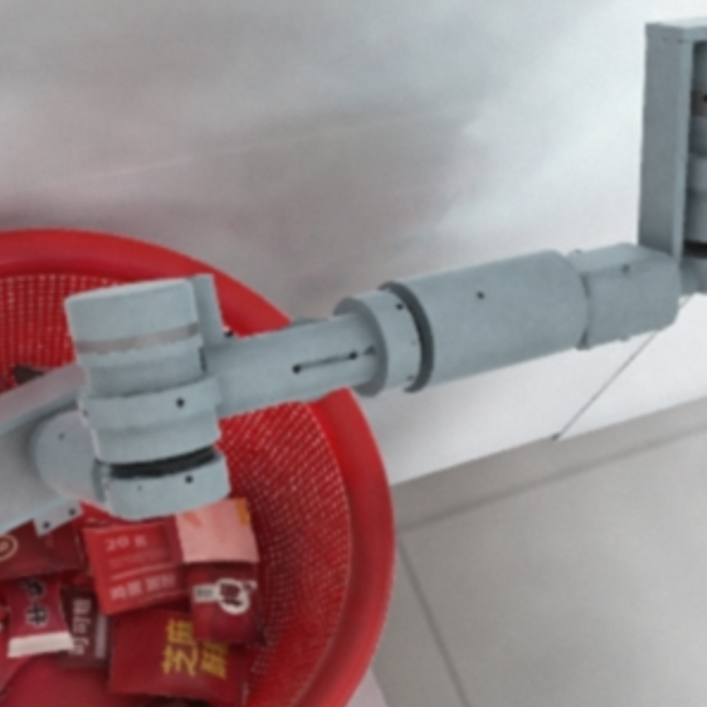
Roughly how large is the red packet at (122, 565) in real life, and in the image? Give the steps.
Physical size ~ 4.8 cm
Edges: (90, 573), (170, 555)
Size in pixels = sqrt((170 - 90)**2 + (573 - 555)**2) = 82 px
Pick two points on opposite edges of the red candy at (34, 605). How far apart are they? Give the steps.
Physical size ~ 5.0 cm
Edges: (30, 573), (42, 652)
Size in pixels = sqrt((42 - 30)**2 + (652 - 573)**2) = 80 px
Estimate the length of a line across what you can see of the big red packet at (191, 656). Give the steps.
Physical size ~ 8.0 cm
Edges: (112, 648), (246, 662)
Size in pixels = sqrt((246 - 112)**2 + (662 - 648)**2) = 135 px
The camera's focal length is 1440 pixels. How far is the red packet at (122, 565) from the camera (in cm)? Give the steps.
Depth = focal length * physical size / size in pixels = 1440 * 4.8 / 82 = 84.3 cm
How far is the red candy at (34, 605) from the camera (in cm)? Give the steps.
Depth = focal length * physical size / size in pixels = 1440 * 5.0 / 80 = 90.0 cm
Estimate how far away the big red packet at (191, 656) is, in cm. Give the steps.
Depth = focal length * physical size / size in pixels = 1440 * 8.0 / 135 = 85.3 cm
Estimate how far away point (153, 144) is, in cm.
79.4
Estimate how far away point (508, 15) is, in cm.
81.7
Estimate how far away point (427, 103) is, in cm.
87.7
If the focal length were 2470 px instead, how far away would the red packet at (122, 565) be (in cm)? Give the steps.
Depth = focal length * physical size / size in pixels = 2470 * 4.8 / 82 = 144.6 cm
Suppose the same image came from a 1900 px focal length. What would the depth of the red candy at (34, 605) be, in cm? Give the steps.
Depth = focal length * physical size / size in pixels = 1900 * 5.0 / 80 = 118.8 cm
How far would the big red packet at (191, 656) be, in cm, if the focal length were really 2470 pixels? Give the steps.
Depth = focal length * physical size / size in pixels = 2470 * 8.0 / 135 = 146.4 cm
